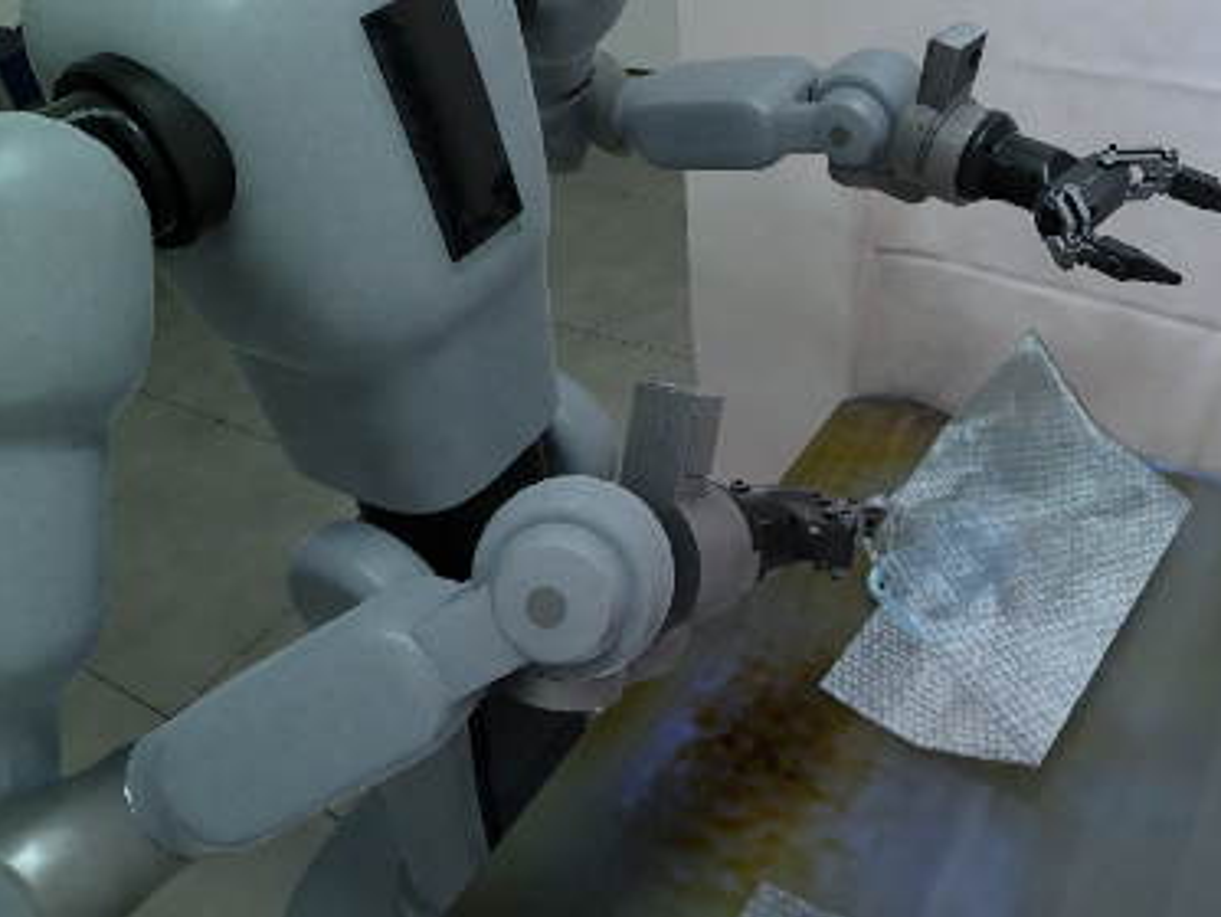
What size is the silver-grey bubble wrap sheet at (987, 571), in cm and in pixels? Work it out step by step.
Actual size ≈ 32.0 cm
Edges: (894, 733), (1086, 403)
Size in the image = √((1086 − 894)² + (733 − 403)²) = 382 px
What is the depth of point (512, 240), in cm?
71.0
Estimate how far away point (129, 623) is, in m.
2.165
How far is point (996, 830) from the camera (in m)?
0.799
